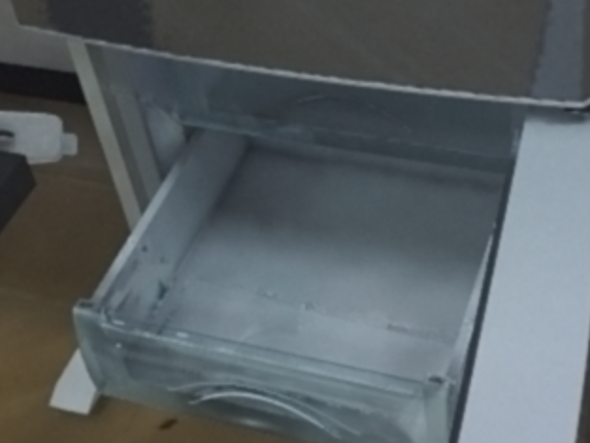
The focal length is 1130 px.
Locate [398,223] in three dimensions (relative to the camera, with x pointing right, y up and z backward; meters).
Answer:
(0.119, -0.002, -1.284)

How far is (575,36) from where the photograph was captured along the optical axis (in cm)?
85.1

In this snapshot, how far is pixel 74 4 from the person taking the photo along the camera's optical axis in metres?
1.030

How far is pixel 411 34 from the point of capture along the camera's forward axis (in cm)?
90.0

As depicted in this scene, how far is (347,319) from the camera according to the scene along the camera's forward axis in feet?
3.936

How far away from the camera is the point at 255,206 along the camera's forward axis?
1334mm

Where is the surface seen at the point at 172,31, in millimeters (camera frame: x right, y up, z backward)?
(-108, 168, -998)

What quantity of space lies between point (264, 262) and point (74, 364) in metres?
0.452

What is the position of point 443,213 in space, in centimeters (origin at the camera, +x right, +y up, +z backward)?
(17.1, 0.9, -128.5)

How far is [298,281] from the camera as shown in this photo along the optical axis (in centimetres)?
124.5

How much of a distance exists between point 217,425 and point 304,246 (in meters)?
0.367

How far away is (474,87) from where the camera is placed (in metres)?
0.918

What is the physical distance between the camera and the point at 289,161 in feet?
4.524

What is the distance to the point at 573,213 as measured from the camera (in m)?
0.847
